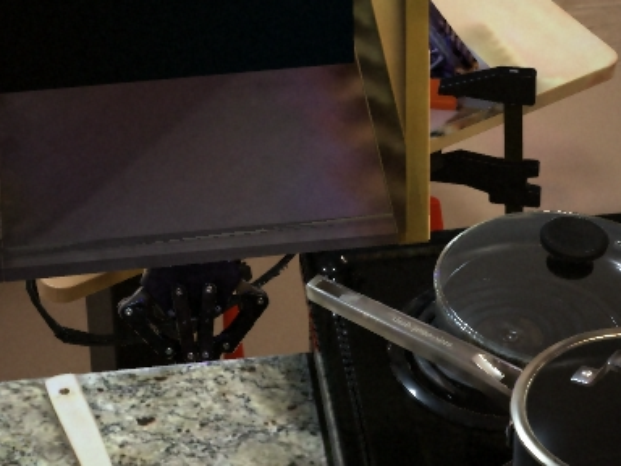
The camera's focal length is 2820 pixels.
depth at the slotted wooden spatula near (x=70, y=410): 2.23 m
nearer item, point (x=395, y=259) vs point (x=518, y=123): point (x=395, y=259)
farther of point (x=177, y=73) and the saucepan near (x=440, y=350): the saucepan near (x=440, y=350)
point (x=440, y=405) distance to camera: 2.15 m
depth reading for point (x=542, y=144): 3.92 m
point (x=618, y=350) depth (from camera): 1.94 m
